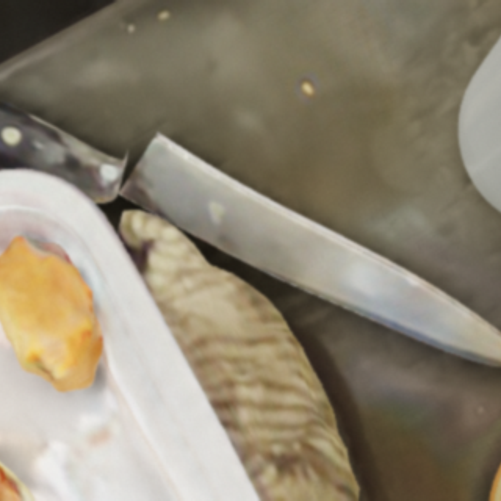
Operator: wondering how long the chicken nugget is
Use cm. Just the number.
Robot: 6.2
Operator: Straight-line distance, the chicken nugget at (x=44, y=331) to the black handled kitchen knife at (x=251, y=238) (cm)? Just the number.
Robot: 9.1
Operator: 7 centimeters of clearance, enough for the chicken nugget?
Robot: yep
